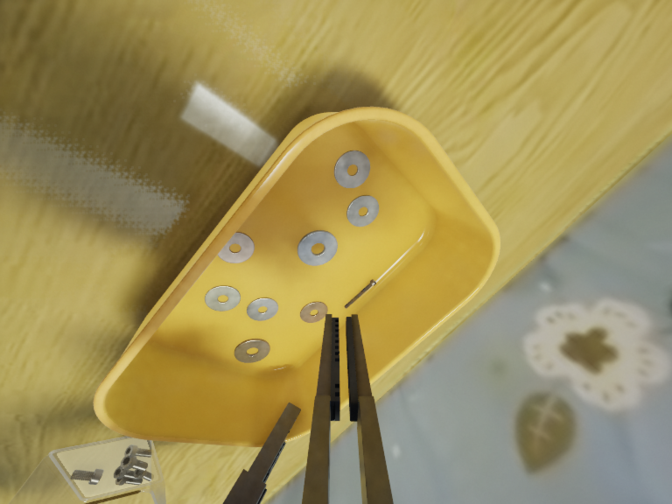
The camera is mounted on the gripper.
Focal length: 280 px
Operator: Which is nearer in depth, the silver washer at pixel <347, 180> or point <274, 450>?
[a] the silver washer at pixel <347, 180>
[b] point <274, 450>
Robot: a
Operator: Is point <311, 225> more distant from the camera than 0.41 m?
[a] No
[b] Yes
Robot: a
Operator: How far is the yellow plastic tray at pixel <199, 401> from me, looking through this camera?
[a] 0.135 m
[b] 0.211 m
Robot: b
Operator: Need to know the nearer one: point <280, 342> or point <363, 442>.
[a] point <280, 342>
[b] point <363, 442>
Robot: b
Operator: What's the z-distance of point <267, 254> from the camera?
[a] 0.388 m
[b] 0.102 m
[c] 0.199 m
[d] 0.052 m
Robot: c
